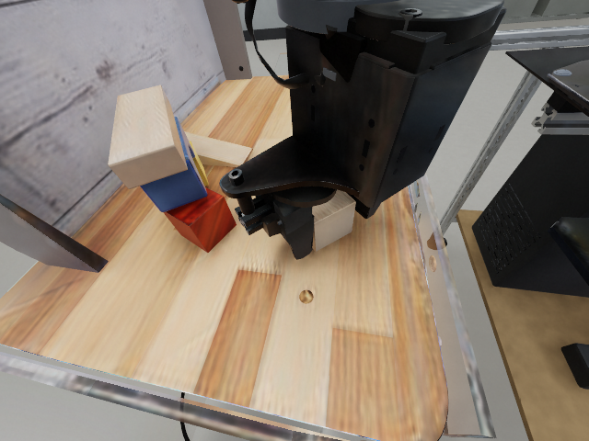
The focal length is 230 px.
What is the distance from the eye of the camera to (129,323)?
13.1 cm

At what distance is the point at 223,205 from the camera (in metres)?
0.150

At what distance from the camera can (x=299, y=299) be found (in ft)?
0.428

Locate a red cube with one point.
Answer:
(212, 221)

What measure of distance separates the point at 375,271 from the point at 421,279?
2.4 centimetres

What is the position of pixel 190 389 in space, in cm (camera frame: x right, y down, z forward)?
(-4.8, 7.8, 10.8)

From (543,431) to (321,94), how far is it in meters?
0.567

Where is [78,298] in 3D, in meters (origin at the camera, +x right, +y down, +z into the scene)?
(-0.133, 0.048, 0.144)

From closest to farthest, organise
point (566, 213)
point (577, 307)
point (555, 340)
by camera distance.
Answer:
1. point (566, 213)
2. point (555, 340)
3. point (577, 307)

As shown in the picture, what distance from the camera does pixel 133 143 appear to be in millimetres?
111

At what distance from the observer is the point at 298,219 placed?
10.0cm

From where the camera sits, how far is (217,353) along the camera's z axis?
11.7 cm

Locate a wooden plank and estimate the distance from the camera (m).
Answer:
(145, 109), 0.136 m

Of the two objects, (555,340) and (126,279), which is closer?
(126,279)

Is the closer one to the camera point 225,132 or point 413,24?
point 413,24

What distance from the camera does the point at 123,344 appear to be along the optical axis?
0.124 meters

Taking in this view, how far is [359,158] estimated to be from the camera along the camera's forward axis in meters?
0.069

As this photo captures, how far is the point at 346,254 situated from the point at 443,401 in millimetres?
78

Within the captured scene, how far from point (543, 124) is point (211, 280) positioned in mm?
307
